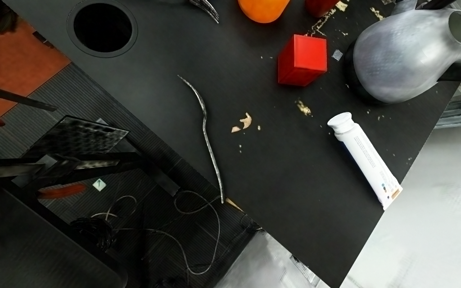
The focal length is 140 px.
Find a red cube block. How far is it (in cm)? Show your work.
Pixel: (297, 58)
Endpoints: (278, 60), (326, 60)
Span in the image = 326 - 278 = 48 px
Physical span ≈ 6.8 cm
Distance from the camera = focal length · physical span / span in the image = 140 · 6.8 / 48 = 19.8 cm
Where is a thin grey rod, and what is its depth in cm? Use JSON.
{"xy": [222, 192], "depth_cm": 19.5}
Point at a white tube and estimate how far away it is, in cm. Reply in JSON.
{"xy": [349, 139], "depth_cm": 21.5}
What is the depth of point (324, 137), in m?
0.239
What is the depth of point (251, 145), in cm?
21.8
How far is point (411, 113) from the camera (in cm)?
27.2
